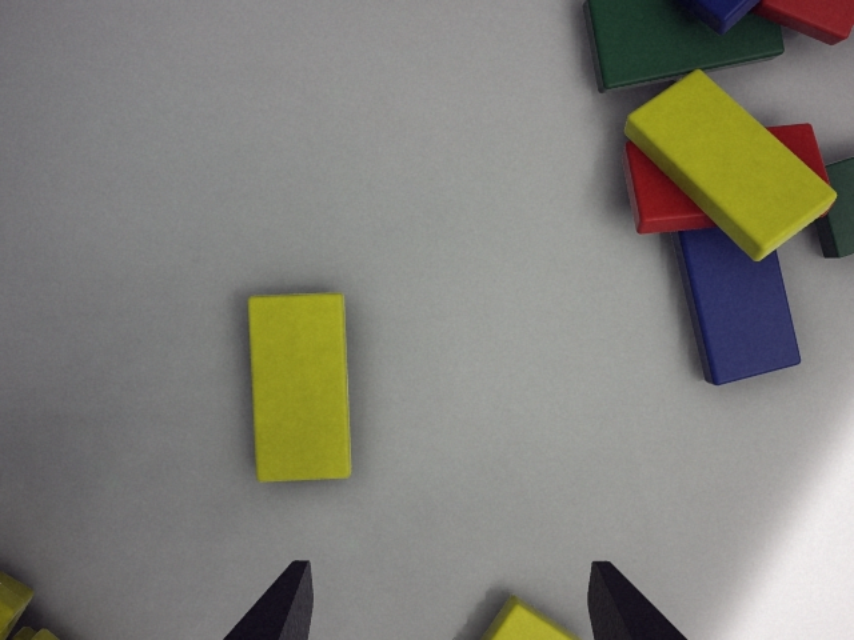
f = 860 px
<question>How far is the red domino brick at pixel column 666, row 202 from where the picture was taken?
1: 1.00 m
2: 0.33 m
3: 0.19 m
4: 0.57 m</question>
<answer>3: 0.19 m</answer>
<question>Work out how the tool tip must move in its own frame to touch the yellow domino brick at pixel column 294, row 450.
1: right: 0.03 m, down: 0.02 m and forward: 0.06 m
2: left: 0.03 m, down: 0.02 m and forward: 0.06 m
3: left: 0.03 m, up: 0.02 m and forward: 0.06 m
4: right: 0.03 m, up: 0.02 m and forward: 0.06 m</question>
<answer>2: left: 0.03 m, down: 0.02 m and forward: 0.06 m</answer>
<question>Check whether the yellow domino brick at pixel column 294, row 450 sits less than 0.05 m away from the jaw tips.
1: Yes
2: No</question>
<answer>2: No</answer>
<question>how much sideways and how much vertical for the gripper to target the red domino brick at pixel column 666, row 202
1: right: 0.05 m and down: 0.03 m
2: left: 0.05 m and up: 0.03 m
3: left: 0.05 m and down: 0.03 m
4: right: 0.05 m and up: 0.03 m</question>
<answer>4: right: 0.05 m and up: 0.03 m</answer>
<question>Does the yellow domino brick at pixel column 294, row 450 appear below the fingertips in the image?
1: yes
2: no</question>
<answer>2: no</answer>
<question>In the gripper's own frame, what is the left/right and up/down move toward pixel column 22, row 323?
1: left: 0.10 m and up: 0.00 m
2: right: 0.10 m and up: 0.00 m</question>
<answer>1: left: 0.10 m and up: 0.00 m</answer>
